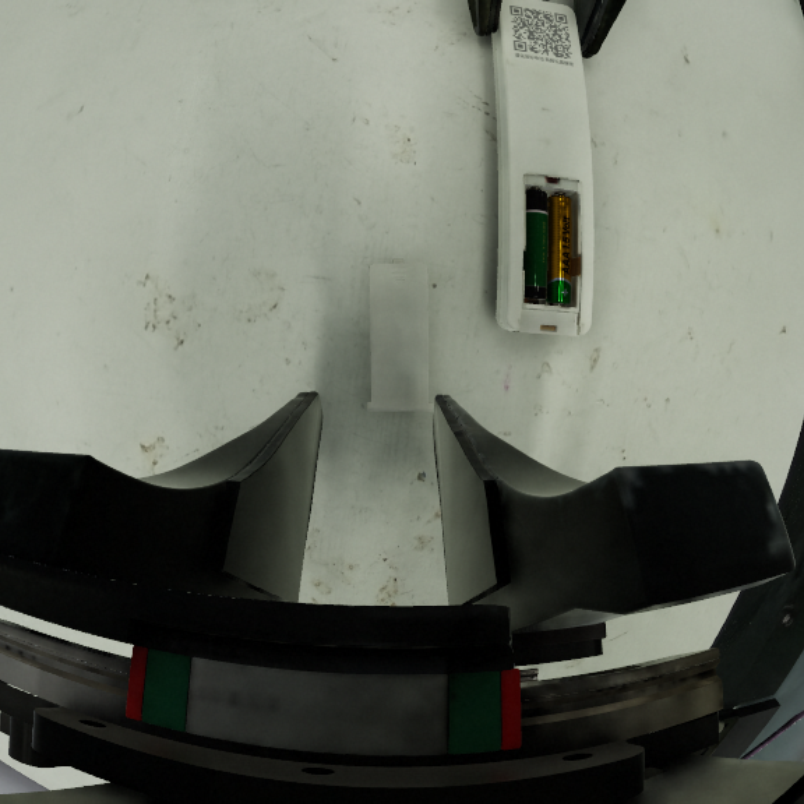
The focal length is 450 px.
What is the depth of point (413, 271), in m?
0.177
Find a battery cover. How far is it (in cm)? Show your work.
Location: (409, 374)
Opposite edges: (399, 258), (399, 411)
Size in pixels = 411 - 258 = 153 px
True size ~ 6.3 cm
Depth = focal length * true size / size in pixels = 450 * 6.3 / 153 = 18.5 cm
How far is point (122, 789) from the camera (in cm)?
2.2
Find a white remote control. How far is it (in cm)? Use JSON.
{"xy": [557, 166], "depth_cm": 14.6}
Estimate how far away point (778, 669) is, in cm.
21.0
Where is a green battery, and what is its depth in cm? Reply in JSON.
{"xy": [531, 257], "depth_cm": 15.7}
